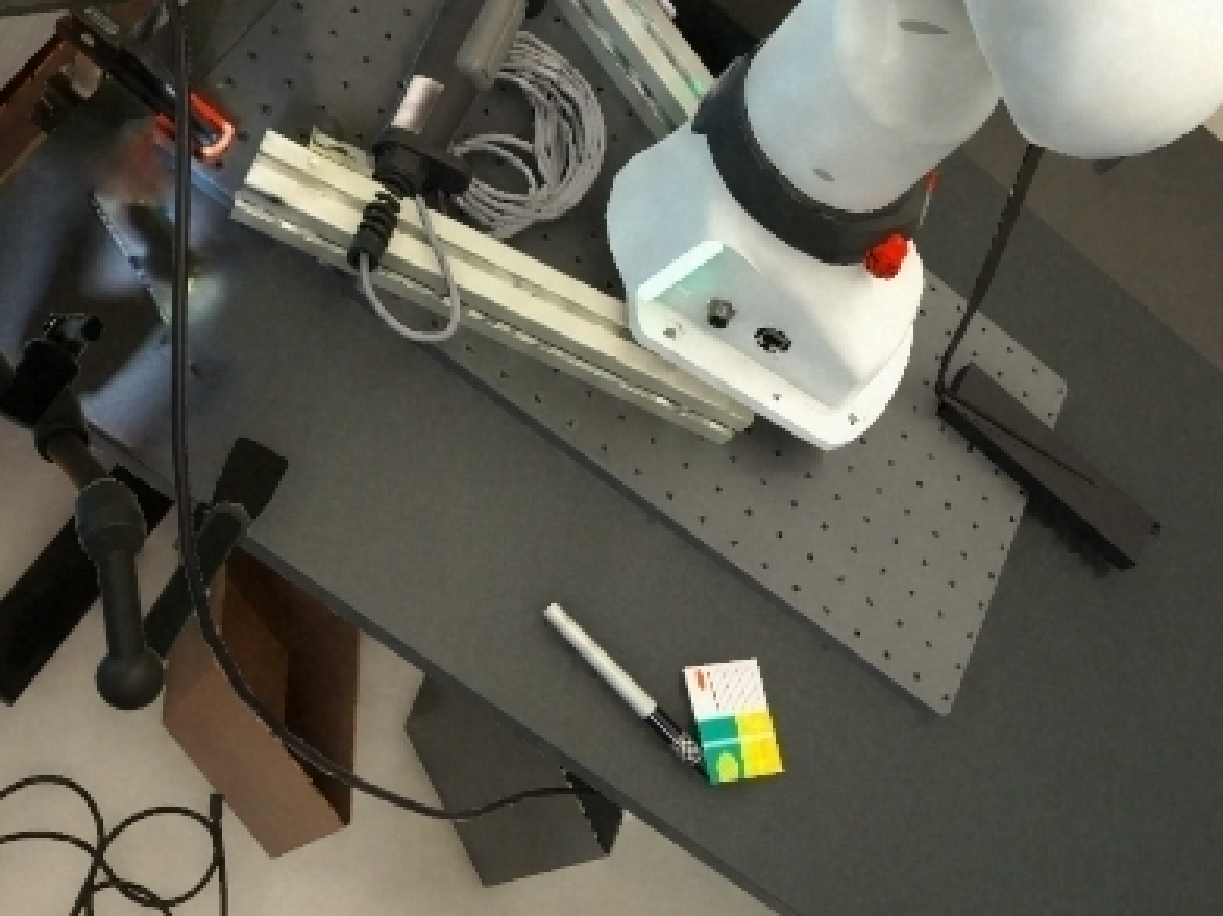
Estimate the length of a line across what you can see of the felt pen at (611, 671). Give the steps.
True size ≈ 13.4 cm
Opposite edges: (546, 606), (706, 766)
Size in pixels = √((706 - 546)² + (766 - 606)²) = 226 px
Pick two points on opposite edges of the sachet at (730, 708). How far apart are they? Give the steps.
True size ≈ 7.0 cm
Opposite edges: (720, 663), (747, 778)
Size in pixels = √((747 - 720)² + (778 - 663)²) = 118 px
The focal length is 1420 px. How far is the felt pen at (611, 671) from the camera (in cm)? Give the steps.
Depth = focal length × true size / size in pixels = 1420 × 13.4 / 226 = 84.2 cm
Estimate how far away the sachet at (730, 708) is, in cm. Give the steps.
Depth = focal length × true size / size in pixels = 1420 × 7.0 / 118 = 84.2 cm
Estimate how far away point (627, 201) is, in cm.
85.1
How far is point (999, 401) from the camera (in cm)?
100.5
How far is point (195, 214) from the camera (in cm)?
81.2
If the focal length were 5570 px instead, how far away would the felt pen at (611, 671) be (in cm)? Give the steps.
Depth = focal length × true size / size in pixels = 5570 × 13.4 / 226 = 330.3 cm
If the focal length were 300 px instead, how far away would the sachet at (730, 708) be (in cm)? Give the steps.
Depth = focal length × true size / size in pixels = 300 × 7.0 / 118 = 17.8 cm
